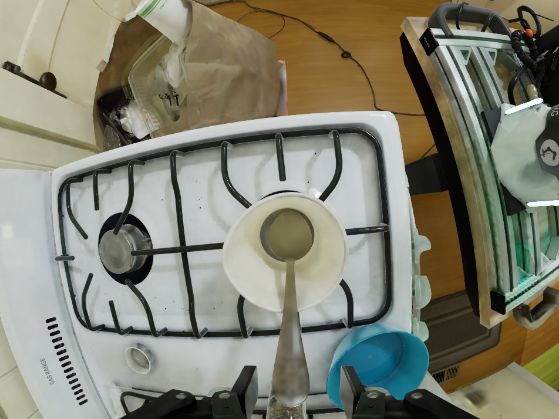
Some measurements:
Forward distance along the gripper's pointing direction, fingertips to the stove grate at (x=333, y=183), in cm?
10.1 cm
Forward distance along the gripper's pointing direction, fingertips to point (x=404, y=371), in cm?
15.2 cm
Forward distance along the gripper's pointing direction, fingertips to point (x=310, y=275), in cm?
8.9 cm
